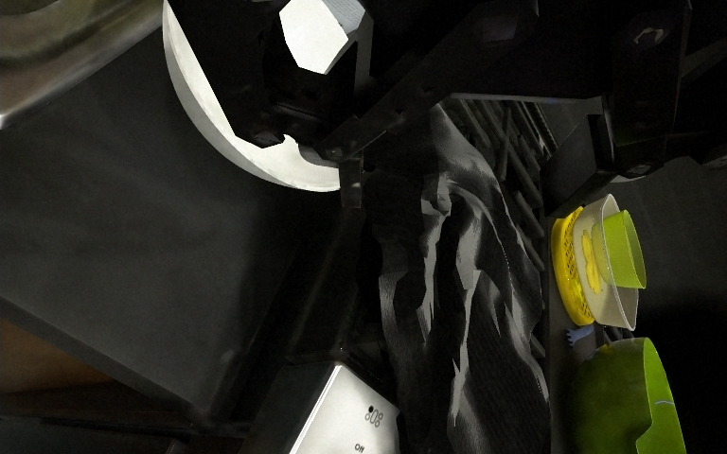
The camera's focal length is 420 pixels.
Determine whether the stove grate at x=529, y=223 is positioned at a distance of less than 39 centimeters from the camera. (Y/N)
N
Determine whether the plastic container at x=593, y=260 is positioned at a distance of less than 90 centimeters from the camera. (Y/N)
Y
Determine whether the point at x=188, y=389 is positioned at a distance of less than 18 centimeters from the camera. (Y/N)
N
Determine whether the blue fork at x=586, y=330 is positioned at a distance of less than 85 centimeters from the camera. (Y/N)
Y
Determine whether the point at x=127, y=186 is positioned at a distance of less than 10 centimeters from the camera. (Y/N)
N
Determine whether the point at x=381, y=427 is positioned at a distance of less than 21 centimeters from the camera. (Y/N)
N
